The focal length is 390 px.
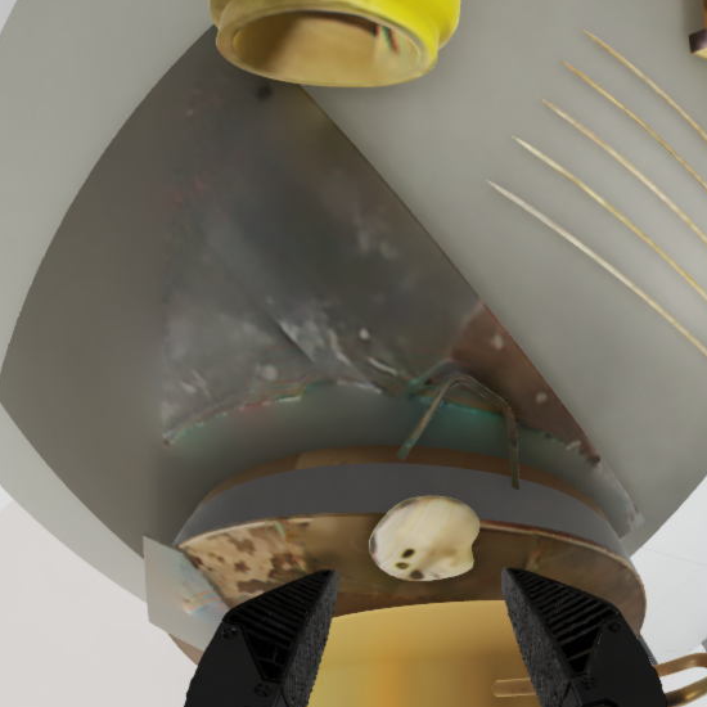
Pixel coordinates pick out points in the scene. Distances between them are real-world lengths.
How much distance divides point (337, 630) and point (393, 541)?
8.4 cm

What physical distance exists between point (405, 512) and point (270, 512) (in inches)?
2.83

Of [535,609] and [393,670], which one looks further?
[393,670]

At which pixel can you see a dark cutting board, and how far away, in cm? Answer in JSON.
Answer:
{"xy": [241, 248], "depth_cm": 20.0}

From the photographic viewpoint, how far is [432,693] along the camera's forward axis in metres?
0.132

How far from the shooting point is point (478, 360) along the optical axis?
202 mm

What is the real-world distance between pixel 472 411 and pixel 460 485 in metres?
0.044

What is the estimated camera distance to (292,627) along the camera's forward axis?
0.100 m

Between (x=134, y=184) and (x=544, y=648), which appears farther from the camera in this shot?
(x=134, y=184)

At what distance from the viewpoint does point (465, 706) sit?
0.121 metres

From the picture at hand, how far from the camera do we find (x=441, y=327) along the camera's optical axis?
19.9cm

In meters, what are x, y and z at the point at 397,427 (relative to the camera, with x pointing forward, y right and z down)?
(0.223, 0.025, 0.043)

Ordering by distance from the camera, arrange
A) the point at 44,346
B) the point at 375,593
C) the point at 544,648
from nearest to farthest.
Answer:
the point at 544,648 → the point at 375,593 → the point at 44,346

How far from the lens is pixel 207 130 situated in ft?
0.593

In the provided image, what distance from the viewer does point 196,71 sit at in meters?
0.169

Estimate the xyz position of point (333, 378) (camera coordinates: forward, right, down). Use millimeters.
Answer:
(218, -11, 14)

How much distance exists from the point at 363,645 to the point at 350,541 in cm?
6.4

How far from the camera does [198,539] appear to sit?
19.8cm
